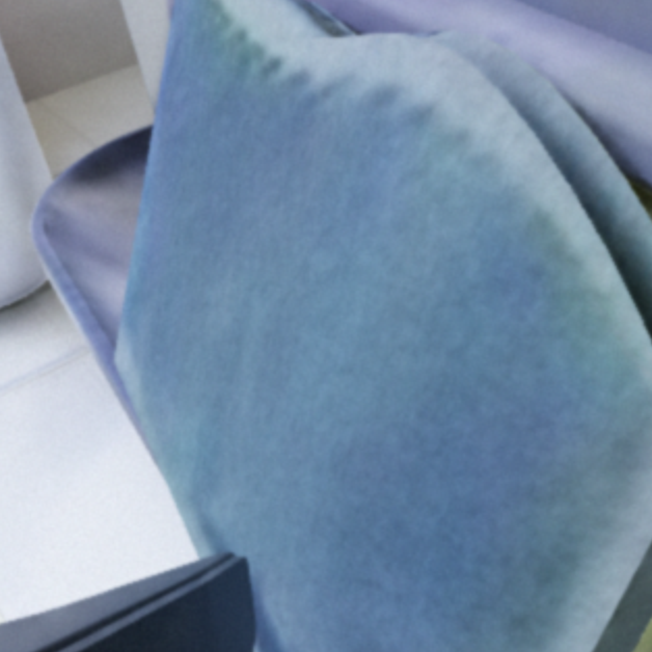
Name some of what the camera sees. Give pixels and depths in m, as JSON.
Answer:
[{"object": "sponge", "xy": [507, 354], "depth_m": 0.077}]

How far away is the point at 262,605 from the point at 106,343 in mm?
82

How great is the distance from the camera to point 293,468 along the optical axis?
11.4 cm

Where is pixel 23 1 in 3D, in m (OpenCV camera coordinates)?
(-0.122, -0.132, 0.403)

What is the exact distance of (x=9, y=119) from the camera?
28.1cm

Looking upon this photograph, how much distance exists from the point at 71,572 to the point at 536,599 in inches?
6.19

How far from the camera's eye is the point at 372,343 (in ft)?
0.315

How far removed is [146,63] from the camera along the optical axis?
8.78 inches

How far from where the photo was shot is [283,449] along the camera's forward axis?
11.6 cm

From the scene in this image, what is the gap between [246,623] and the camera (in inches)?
3.89

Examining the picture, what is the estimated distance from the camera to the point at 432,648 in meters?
0.088

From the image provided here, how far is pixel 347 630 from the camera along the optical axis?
102 mm

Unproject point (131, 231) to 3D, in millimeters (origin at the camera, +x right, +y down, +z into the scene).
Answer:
(-49, -24, 252)

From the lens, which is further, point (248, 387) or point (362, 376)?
point (248, 387)

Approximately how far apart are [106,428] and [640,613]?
193 mm

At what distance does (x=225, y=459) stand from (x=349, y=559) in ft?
0.122
